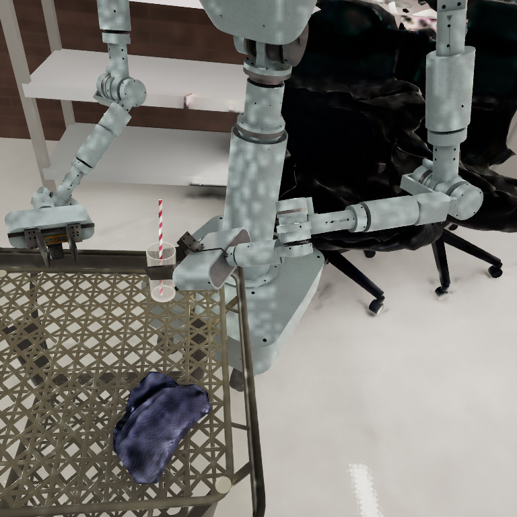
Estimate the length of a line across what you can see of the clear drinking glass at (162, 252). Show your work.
Physical size ≈ 6.1 cm
Opposite edges: (146, 254), (175, 252)
Apparent size = √((175 − 146)² + (254 − 252)²) = 29 px
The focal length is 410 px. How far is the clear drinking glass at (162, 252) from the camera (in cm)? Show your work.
Depth = focal length × physical size / apparent size = 410 × 6.1 / 29 = 86.2 cm
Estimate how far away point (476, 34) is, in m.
1.901
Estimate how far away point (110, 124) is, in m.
1.017
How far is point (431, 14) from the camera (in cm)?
193.3
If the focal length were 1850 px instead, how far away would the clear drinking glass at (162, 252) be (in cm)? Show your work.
Depth = focal length × physical size / apparent size = 1850 × 6.1 / 29 = 389.1 cm
